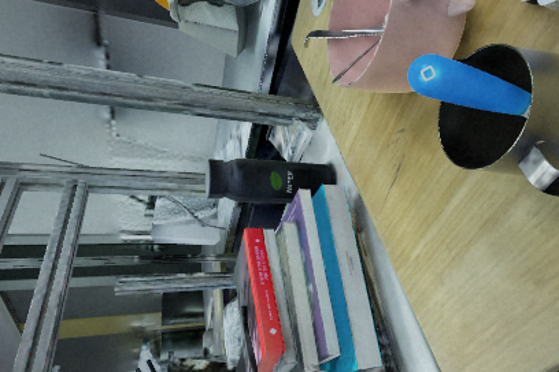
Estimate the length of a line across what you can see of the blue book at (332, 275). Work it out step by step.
Physical size ≈ 27.6 cm
Edge pixels: (316, 192), (352, 371)
Apparent size = √((352 - 316)² + (371 - 192)²) = 183 px
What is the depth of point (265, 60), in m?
1.198
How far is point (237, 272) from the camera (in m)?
0.722
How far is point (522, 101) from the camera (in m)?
0.215
